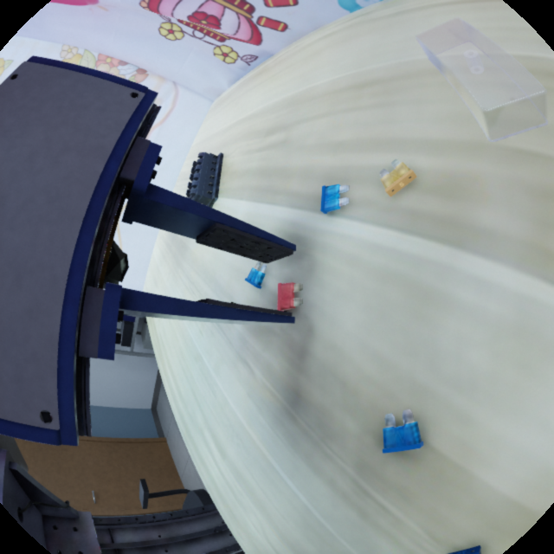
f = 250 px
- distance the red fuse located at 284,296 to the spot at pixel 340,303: 43 millimeters.
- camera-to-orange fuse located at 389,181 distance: 115 millimeters.
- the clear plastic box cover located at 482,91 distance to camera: 59 millimeters.
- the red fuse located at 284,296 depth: 162 millimeters.
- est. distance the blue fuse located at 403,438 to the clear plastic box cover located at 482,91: 159 millimeters.
